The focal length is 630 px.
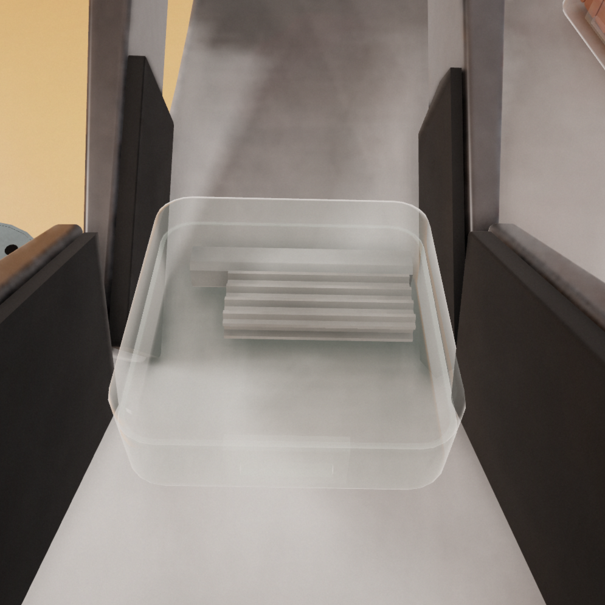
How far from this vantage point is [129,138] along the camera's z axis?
0.353 feet

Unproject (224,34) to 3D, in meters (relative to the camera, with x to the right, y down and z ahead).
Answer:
(-0.022, -0.077, 0.180)

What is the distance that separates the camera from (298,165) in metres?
0.16

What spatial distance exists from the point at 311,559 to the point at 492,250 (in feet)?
0.22

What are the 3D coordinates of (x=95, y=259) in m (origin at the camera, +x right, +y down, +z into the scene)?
(-0.029, -0.006, 0.087)

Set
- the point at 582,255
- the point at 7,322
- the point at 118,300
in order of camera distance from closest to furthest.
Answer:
the point at 7,322
the point at 118,300
the point at 582,255

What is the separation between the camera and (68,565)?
11.1 centimetres

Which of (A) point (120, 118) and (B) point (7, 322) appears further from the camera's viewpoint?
(A) point (120, 118)

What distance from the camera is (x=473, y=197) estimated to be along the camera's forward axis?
0.11m

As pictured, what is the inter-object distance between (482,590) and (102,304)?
3.23 inches

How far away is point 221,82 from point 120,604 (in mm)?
129

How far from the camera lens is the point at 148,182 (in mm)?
115

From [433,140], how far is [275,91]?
2.47 inches

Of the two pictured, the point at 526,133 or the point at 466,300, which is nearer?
the point at 466,300

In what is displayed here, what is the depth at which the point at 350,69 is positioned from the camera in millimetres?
175

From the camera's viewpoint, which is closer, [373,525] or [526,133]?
[373,525]

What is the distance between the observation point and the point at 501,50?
11.1 centimetres

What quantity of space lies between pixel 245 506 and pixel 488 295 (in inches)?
2.50

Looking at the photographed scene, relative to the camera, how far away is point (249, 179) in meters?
0.15

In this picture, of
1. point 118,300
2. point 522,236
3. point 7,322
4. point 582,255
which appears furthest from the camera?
point 582,255

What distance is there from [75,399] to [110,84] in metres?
0.06

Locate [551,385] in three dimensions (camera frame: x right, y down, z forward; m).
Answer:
(0.024, 0.008, 0.061)

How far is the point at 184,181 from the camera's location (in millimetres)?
154
